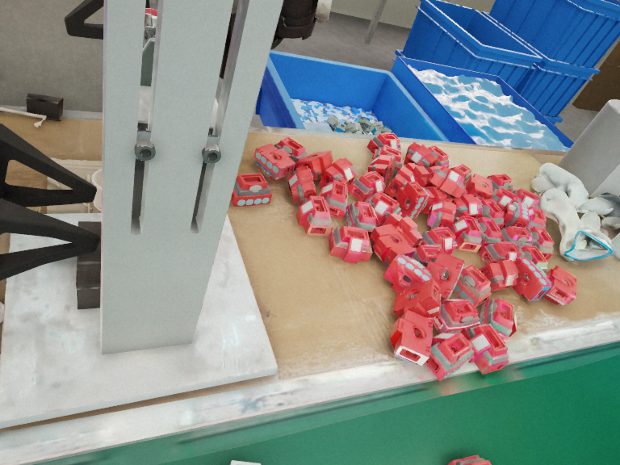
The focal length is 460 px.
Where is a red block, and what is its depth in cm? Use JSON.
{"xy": [444, 348], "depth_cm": 44.6}
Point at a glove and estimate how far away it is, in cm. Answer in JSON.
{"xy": [580, 241], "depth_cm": 67.8}
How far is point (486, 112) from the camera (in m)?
1.285
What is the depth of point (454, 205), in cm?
62.4
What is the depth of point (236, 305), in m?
0.421
